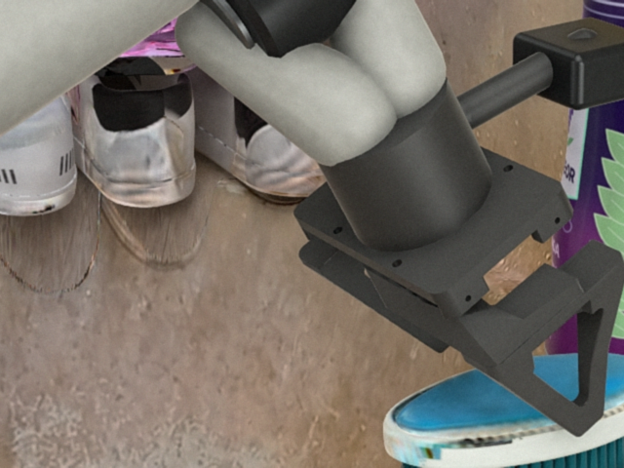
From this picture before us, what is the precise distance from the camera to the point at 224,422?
1.148 meters

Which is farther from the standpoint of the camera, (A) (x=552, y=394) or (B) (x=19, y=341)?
(B) (x=19, y=341)

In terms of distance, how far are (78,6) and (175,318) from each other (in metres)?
0.593

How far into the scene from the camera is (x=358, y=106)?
67.1 cm

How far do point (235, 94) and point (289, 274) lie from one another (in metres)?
0.462

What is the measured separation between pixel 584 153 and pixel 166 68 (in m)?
0.306

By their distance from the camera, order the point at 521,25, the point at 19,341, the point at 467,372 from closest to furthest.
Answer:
the point at 467,372 < the point at 521,25 < the point at 19,341

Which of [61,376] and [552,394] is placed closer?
[552,394]

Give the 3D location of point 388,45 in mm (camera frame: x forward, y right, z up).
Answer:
(678, 27, 67)

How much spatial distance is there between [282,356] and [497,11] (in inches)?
9.79

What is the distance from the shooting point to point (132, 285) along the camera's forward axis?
116.8 cm

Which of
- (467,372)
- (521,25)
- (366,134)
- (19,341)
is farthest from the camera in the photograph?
(19,341)

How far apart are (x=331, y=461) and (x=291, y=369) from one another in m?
0.066

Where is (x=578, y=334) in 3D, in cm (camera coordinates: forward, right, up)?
(72.2, 10.1, -3.8)

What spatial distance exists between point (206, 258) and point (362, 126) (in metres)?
0.493

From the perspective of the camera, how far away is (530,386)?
2.288 feet

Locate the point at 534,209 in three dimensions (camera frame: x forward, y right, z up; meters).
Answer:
(0.688, 0.080, 0.009)

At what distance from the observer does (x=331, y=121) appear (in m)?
0.671

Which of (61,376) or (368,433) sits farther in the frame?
(61,376)

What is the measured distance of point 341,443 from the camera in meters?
1.099

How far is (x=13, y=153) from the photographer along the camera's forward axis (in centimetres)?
108.8

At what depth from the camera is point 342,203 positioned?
0.703 metres

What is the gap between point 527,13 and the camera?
1015mm
